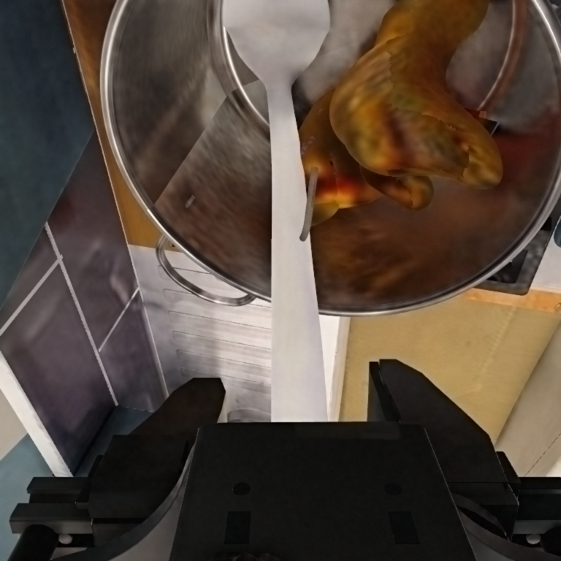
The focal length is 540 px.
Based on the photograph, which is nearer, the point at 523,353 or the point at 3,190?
the point at 3,190

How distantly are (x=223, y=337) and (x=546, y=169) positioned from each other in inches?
9.31

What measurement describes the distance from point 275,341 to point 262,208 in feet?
0.149

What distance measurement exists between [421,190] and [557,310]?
0.142 metres

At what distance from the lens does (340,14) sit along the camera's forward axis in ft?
0.488

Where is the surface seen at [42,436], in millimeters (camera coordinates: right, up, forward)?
(-105, -69, 238)

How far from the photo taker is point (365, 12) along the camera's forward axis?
0.147 metres

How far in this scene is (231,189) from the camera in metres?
0.157

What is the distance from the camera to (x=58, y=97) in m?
0.153

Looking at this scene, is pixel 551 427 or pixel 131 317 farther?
pixel 551 427

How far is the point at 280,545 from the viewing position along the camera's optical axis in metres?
0.051

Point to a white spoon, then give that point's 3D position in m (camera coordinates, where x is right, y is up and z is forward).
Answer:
[279,48], at (0.000, 0.066, 0.154)

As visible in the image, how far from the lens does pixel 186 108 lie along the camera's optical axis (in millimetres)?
148

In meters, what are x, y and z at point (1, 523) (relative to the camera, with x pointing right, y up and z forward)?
(-0.128, -0.111, 0.248)

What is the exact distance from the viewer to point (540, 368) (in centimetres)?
40.3

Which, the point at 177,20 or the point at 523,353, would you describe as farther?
the point at 523,353

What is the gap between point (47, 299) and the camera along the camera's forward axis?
8.73 inches

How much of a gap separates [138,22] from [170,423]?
81 millimetres
